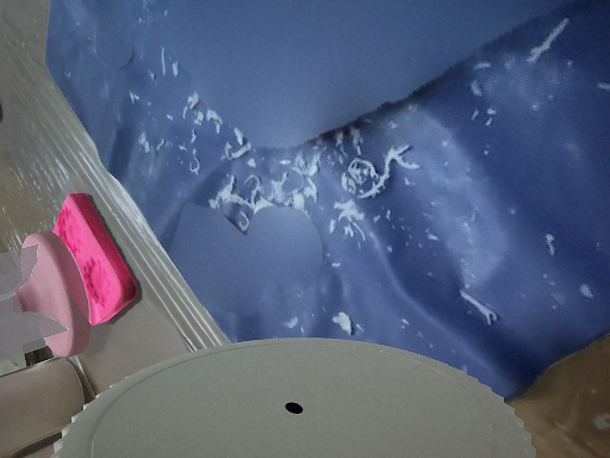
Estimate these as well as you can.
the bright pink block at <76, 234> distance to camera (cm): 34.0
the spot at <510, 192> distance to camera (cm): 16.3
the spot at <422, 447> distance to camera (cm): 8.7
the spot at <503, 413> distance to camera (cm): 9.9
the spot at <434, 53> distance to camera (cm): 17.2
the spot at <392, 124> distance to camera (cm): 18.6
